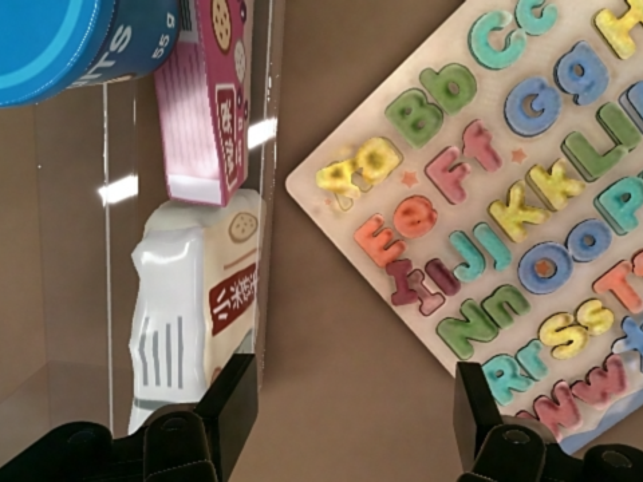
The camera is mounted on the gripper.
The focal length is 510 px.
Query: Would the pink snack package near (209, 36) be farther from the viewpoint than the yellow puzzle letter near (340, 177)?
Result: no
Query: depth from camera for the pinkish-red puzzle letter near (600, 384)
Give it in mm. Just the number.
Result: 354
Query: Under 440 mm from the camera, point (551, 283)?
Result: yes
